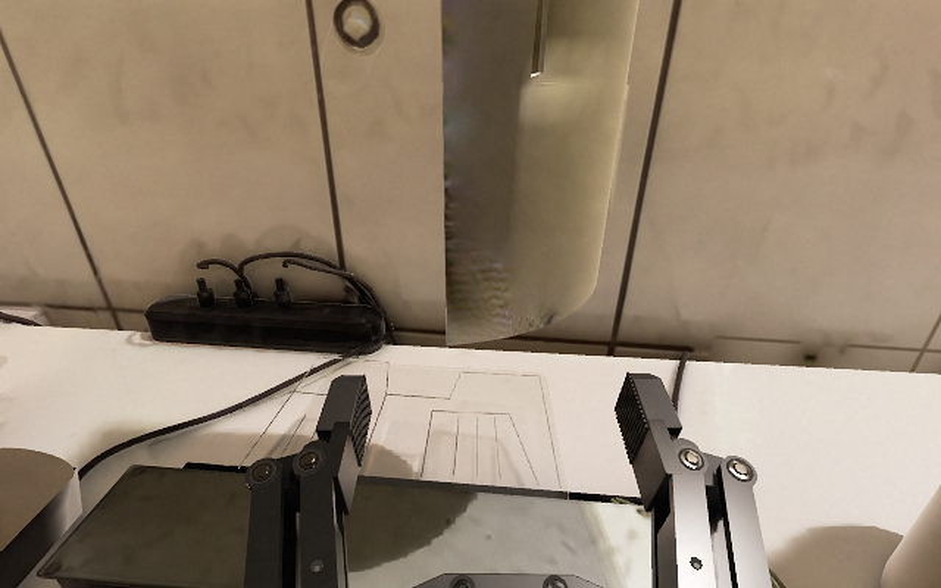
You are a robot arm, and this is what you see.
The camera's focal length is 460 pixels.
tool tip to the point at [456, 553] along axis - 0.6 cm
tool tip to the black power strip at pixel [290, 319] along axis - 29.6 cm
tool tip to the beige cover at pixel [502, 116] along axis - 4.0 cm
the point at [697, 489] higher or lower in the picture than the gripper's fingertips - lower
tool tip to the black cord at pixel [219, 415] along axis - 17.6 cm
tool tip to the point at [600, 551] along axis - 0.7 cm
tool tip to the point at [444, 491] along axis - 3.9 cm
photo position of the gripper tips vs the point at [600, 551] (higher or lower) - higher
